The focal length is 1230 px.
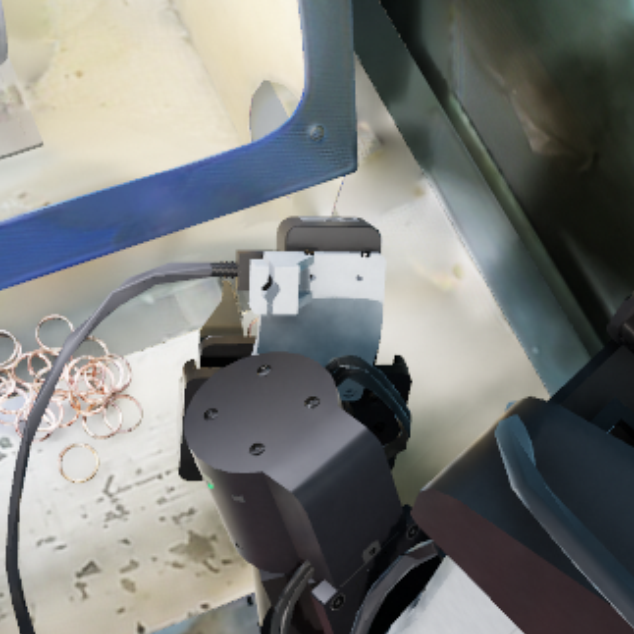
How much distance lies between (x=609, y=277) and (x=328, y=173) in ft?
0.716

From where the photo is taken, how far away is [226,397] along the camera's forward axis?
0.449m

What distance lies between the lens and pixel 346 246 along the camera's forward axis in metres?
0.523

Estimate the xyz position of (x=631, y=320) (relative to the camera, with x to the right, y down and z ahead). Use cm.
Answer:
(6.9, 0.0, 28.0)

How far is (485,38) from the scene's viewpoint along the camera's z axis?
2.377 ft

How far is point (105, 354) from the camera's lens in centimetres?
63.7

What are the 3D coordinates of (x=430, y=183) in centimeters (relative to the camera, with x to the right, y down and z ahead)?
(6.5, -7.7, 70.9)

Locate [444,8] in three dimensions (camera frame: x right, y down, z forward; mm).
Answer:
(79, -191, 758)

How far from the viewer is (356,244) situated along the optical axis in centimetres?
52.3

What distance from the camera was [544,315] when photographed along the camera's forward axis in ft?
2.247

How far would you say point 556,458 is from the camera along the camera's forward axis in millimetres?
237

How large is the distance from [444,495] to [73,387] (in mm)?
403

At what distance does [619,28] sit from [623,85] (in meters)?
0.030

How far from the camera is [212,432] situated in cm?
43.8

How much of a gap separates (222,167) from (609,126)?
22.9cm

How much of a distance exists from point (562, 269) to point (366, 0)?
0.668 feet

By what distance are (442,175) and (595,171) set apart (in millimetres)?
88

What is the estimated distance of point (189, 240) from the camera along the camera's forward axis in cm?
67.1
